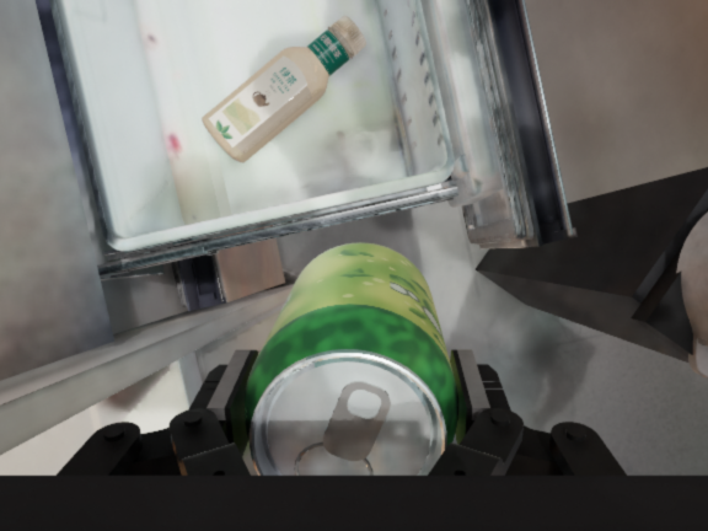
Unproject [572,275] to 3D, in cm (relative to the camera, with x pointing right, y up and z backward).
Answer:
(25.2, -1.2, -64.7)

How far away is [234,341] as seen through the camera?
26.21 inches

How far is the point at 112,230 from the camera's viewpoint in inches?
21.51

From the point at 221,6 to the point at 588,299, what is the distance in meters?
0.544

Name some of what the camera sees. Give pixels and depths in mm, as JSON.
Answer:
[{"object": "drink bottle", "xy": [255, 111], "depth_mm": 622}]

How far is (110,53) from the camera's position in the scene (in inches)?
24.09

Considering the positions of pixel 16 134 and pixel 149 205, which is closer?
pixel 16 134

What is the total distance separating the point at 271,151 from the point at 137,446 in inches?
22.17

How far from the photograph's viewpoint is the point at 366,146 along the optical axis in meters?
0.673

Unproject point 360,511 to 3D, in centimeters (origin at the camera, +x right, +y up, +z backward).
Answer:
(0.0, -1.4, -3.2)

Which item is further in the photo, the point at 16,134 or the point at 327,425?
the point at 16,134

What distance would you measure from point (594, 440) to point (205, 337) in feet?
1.367

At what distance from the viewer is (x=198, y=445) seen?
143 millimetres

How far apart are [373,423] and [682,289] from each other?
1.278ft

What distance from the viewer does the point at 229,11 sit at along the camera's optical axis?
2.220 feet

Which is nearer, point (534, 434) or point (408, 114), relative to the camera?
point (534, 434)

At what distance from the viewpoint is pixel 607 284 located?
21.20 inches

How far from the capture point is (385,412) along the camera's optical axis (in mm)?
156
